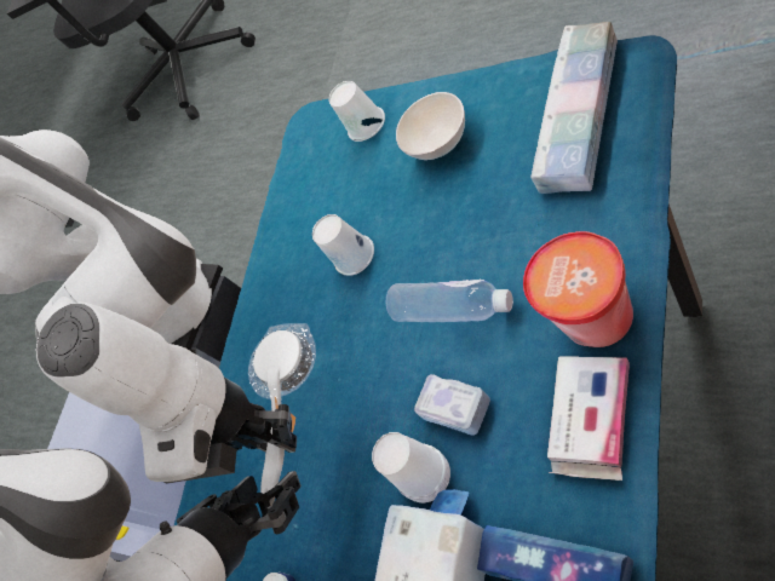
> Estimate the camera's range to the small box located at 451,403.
100.6cm.
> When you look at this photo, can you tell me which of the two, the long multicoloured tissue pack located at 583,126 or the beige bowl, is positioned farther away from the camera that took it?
The beige bowl.
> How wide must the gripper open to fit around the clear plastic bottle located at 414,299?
5.5cm.
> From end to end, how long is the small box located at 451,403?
9.2cm.
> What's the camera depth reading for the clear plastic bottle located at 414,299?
107.8cm.
